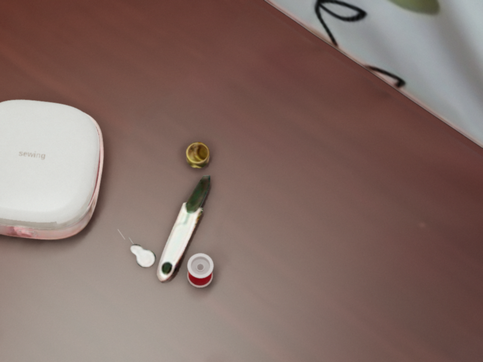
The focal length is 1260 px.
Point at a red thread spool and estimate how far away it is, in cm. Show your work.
Pixel: (198, 262)
Endpoints: (188, 270), (212, 270)
Apparent size = 212 − 188 = 24 px
True size ≈ 2.1 cm
Distance = focal length × true size ÷ apparent size = 1260 × 2.1 ÷ 24 = 110.2 cm
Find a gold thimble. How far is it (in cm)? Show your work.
Pixel: (198, 152)
Endpoints: (198, 141), (198, 168)
Apparent size = 168 − 141 = 27 px
True size ≈ 2.4 cm
Distance = focal length × true size ÷ apparent size = 1260 × 2.4 ÷ 27 = 112.0 cm
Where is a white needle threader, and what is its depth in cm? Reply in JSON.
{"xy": [145, 260], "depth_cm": 111.6}
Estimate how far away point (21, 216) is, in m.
1.08
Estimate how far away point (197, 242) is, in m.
1.13
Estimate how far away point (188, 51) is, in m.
1.20
